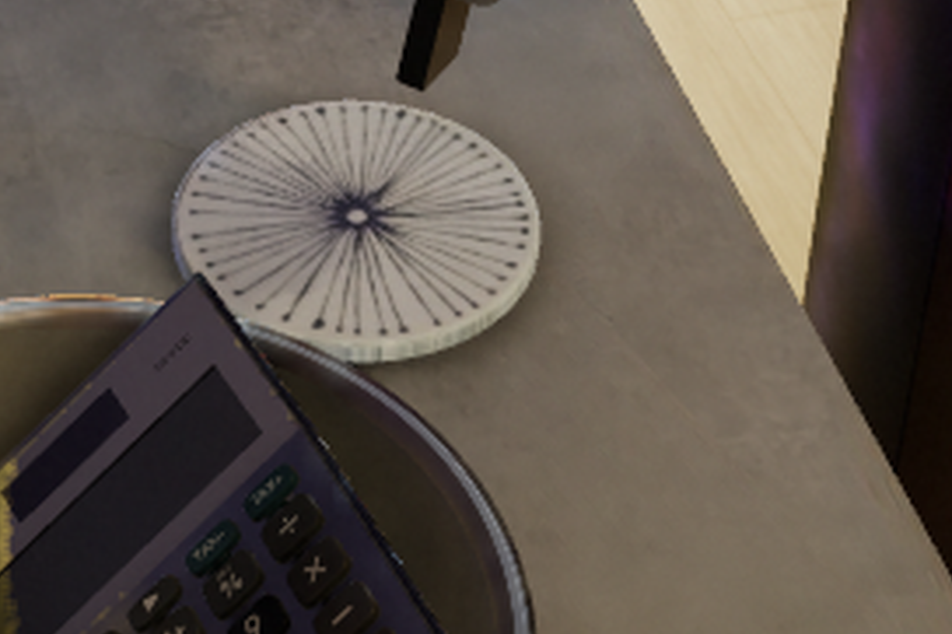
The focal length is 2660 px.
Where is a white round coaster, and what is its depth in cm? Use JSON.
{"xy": [299, 257], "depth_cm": 73.8}
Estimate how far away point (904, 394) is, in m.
1.203
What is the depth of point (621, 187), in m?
0.775
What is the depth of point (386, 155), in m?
0.774
